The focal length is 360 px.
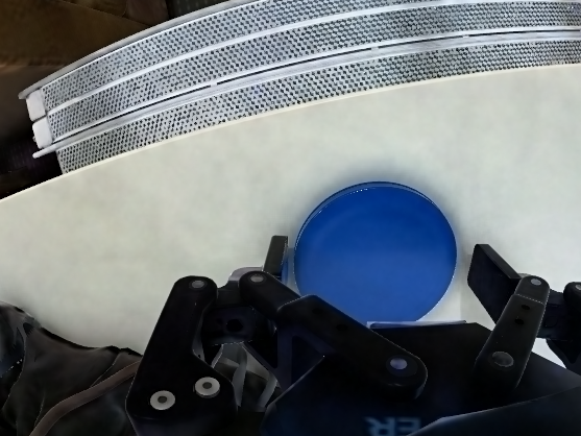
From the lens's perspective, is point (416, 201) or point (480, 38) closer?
point (416, 201)

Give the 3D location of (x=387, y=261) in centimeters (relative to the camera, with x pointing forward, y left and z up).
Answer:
(16.0, -4.4, -2.0)

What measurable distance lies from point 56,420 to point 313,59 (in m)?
0.321

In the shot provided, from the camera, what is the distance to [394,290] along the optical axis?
0.164m

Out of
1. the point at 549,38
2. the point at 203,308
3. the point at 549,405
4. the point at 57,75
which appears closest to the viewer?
the point at 549,405

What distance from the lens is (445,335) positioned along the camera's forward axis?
0.292ft

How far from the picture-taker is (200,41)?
29.5 centimetres

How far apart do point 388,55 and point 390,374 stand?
11.44 inches

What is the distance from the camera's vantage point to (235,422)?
70 millimetres

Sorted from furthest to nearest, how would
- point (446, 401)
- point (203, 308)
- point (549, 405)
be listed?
point (203, 308), point (446, 401), point (549, 405)

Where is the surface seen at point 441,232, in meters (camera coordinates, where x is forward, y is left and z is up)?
(0.153, -0.068, -0.007)

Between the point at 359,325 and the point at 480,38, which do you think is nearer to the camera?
the point at 359,325

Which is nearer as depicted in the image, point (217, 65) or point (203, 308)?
point (203, 308)

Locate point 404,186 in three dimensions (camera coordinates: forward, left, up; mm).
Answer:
(154, -51, 14)

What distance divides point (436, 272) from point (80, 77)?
0.370 metres

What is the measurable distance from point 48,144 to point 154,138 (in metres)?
0.146

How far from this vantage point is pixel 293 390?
7.3 cm

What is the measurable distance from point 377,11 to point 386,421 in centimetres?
31.3

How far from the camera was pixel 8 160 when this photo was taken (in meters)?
1.009

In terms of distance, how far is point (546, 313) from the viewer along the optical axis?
0.339 ft

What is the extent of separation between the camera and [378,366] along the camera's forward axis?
0.230 feet

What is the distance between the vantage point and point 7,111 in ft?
1.575
